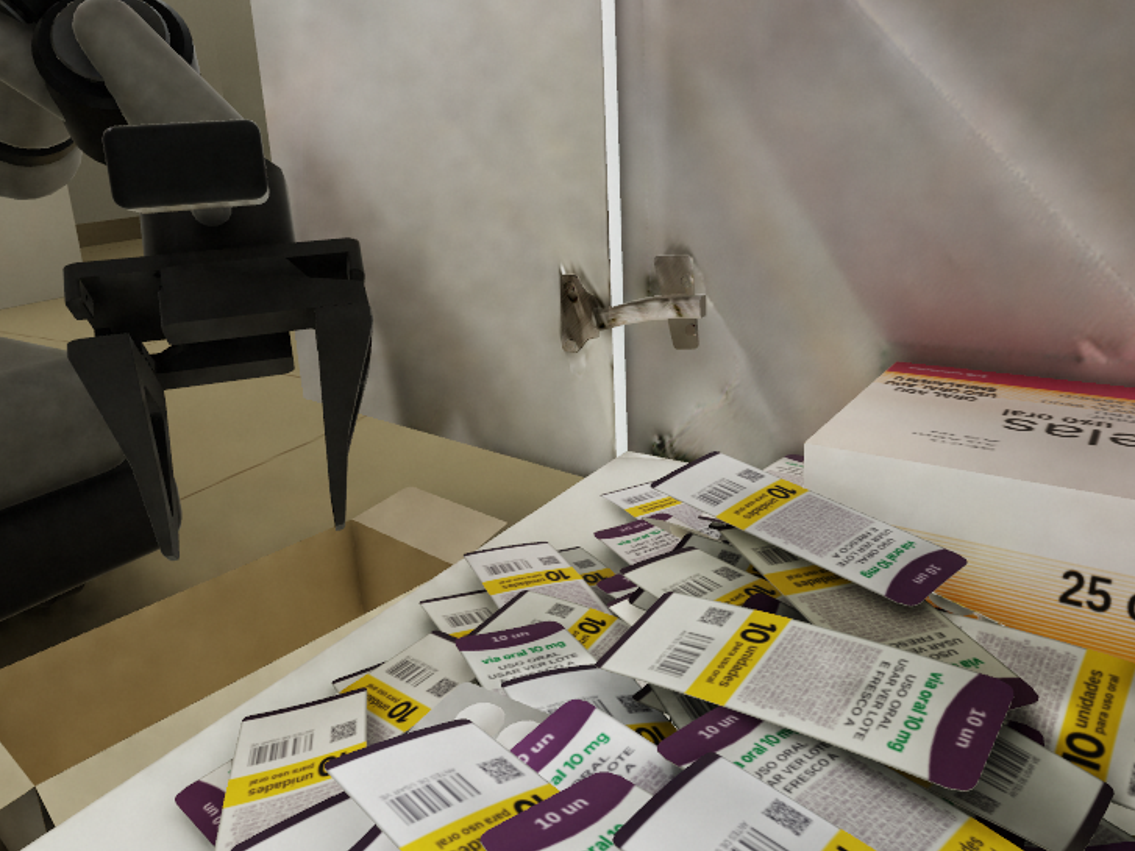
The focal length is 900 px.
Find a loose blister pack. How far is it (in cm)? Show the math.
Position in the image: (865, 711)
Endpoints: (638, 618), (994, 741)
Span in the image = sqrt((994 - 638)^2 + (741 - 618)^2) = 377 px
Actual span: about 10.2 cm
Distance = focal length * actual span / span in the image = 900 * 10.2 / 377 = 24.4 cm
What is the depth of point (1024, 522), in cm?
30.5
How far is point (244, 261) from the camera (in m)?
0.323
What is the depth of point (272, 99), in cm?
67.2
